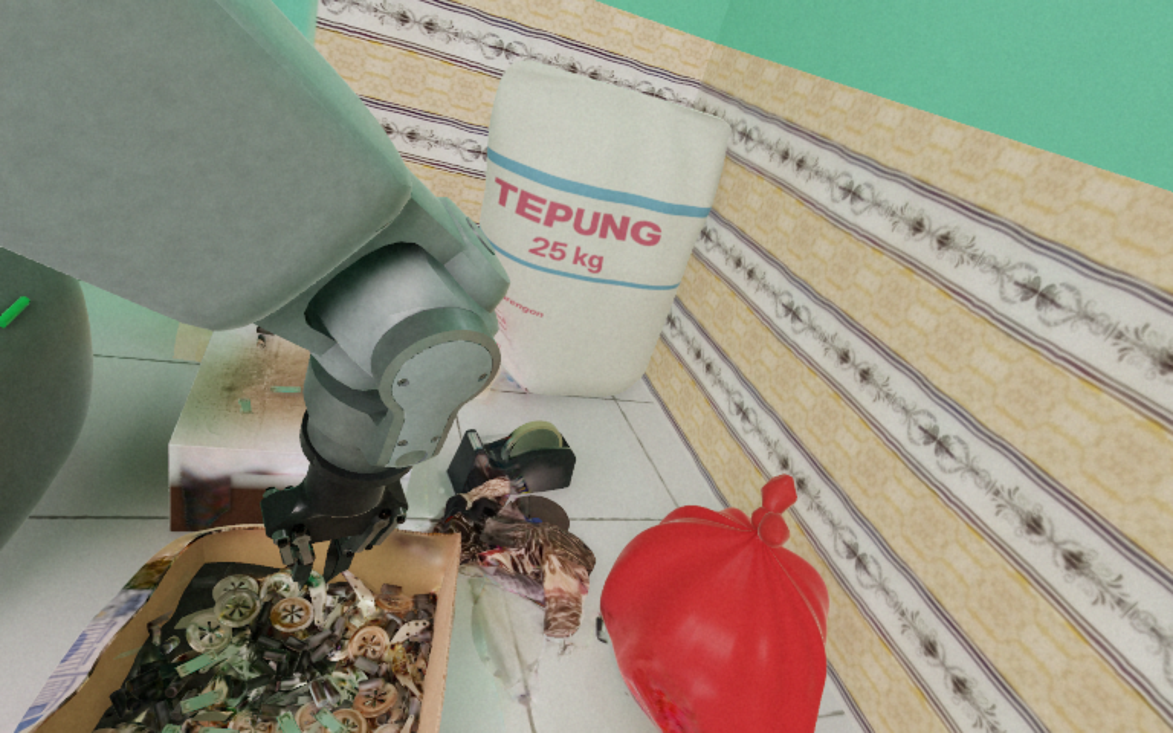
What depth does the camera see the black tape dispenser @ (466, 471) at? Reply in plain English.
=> Depth: 844 millimetres.
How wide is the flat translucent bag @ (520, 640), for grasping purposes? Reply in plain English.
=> 80 millimetres or so.
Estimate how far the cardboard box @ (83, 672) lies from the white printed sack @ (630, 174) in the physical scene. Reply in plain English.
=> Around 856 millimetres.
